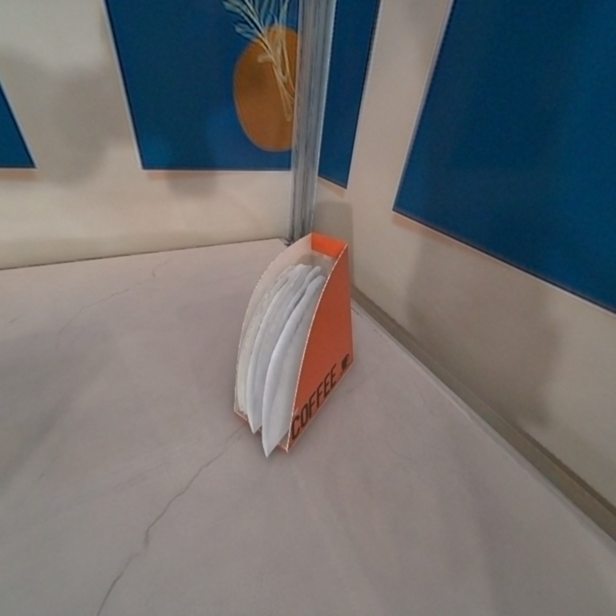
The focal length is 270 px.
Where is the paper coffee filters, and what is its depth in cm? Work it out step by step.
Position in the image: (254, 391)
Edges: (247, 416), (296, 266)
Apparent size = √((296 - 247)² + (416 - 266)²) = 158 px
Real size ≈ 13.0 cm
Depth = focal length · real size / apparent size = 270 · 13.0 / 158 = 22.2 cm
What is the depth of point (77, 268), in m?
0.419
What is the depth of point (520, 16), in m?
0.215
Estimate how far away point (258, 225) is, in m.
0.560
